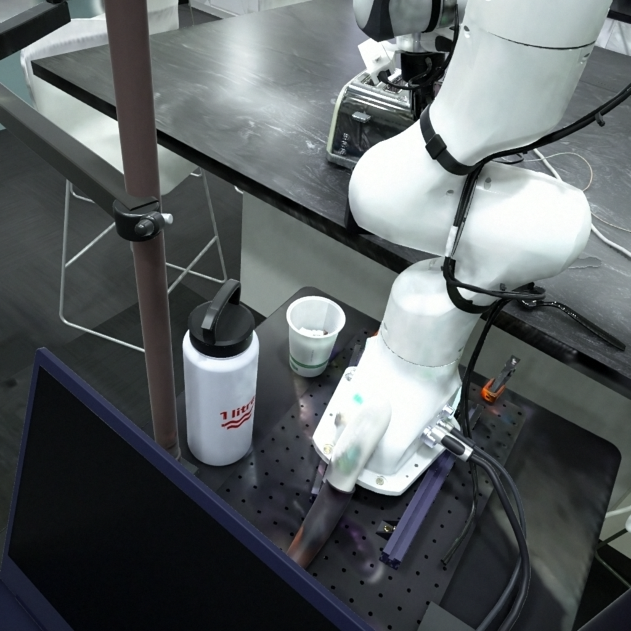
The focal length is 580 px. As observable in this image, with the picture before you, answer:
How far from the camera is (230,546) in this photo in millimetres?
369

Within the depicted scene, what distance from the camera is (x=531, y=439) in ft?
2.946

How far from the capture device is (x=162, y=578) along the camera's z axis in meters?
0.414

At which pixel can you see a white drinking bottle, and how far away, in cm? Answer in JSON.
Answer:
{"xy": [227, 376], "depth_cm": 66.9}

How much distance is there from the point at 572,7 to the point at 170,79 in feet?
4.348

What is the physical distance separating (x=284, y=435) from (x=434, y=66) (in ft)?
2.118

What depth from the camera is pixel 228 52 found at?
5.717ft

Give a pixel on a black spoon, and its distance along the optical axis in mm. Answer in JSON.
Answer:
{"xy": [532, 304], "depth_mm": 998}

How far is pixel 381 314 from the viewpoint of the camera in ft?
6.271

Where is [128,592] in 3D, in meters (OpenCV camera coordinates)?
(-0.143, 0.212, 0.441)

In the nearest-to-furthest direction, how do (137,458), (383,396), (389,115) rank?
1. (137,458)
2. (383,396)
3. (389,115)

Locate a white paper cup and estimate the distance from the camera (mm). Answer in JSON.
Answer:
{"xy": [303, 347], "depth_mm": 881}

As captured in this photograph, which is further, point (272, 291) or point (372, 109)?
point (272, 291)

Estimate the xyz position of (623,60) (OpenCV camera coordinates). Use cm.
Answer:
(115.1, -95.5, 215.0)

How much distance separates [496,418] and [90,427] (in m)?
0.659

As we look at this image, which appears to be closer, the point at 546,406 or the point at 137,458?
the point at 137,458

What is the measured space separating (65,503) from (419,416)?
423 mm

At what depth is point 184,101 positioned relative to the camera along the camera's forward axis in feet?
4.767

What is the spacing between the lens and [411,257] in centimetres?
106.4

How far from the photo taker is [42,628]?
0.524 metres
